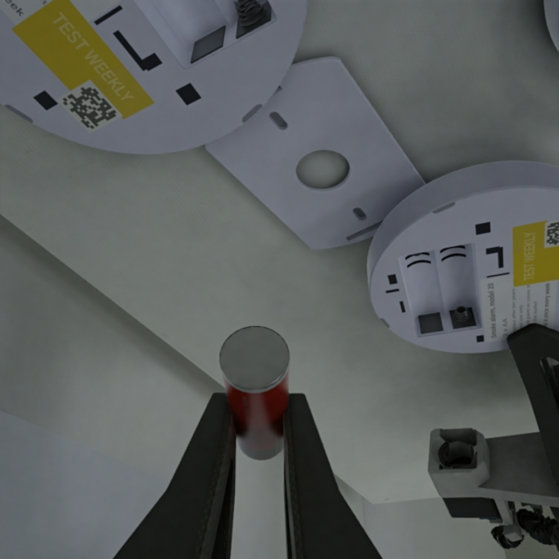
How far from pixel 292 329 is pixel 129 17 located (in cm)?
21.5

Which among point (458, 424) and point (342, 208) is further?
point (458, 424)

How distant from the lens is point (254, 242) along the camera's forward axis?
25.0 centimetres

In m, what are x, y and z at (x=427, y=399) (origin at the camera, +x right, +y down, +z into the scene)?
(0.113, 0.092, 0.391)

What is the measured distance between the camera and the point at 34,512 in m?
0.248

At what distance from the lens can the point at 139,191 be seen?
8.80 inches

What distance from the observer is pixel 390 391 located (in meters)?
0.380

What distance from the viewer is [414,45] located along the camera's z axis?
0.170 m

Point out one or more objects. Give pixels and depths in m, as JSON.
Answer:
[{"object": "red battery", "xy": [261, 371], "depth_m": 0.099}]

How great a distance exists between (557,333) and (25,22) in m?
0.223

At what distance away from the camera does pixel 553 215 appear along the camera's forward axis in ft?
0.587

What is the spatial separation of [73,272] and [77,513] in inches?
5.41

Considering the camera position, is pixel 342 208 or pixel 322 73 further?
pixel 342 208

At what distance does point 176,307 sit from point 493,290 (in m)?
0.170

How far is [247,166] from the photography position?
0.206 m

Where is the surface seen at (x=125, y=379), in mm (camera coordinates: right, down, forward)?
(-100, 65, 333)

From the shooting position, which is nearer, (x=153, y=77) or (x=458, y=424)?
(x=153, y=77)

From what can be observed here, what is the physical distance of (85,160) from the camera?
0.691 ft
